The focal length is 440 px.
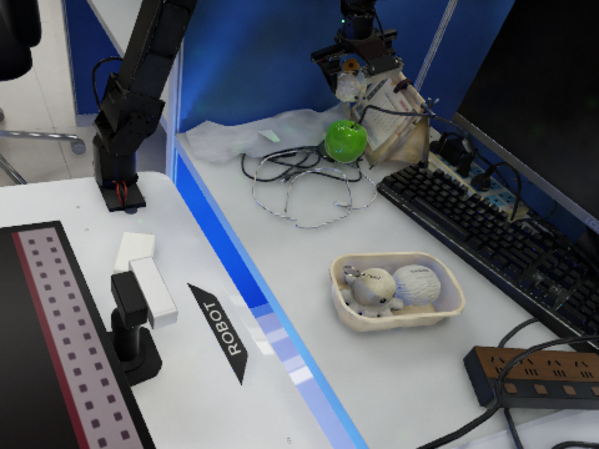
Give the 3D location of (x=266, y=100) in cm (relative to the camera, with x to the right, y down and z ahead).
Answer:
(-6.6, -24.8, 88.7)

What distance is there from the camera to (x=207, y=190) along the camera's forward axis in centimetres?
73.7

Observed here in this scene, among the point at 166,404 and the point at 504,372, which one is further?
the point at 166,404

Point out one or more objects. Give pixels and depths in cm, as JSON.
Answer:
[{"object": "black keyboard", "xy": [512, 255], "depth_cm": 71.4}, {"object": "white plastic wrap", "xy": [214, 135], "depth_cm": 81.3}]

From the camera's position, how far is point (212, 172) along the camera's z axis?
76.9cm

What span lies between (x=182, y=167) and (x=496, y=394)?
748 millimetres

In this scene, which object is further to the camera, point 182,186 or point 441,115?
point 441,115

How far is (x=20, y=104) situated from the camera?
6.706 ft

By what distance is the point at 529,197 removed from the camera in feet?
2.962

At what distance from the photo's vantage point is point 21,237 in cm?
47.8

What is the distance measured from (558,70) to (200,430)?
2.259ft

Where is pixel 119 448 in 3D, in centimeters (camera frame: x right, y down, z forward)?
(-14.2, 17.6, 34.9)

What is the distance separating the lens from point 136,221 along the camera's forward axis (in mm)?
640

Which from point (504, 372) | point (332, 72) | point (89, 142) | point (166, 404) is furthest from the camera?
point (89, 142)

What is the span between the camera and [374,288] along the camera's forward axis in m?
0.568

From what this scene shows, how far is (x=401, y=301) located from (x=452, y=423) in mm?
163

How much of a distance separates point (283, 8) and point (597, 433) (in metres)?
0.779

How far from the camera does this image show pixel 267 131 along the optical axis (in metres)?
0.830
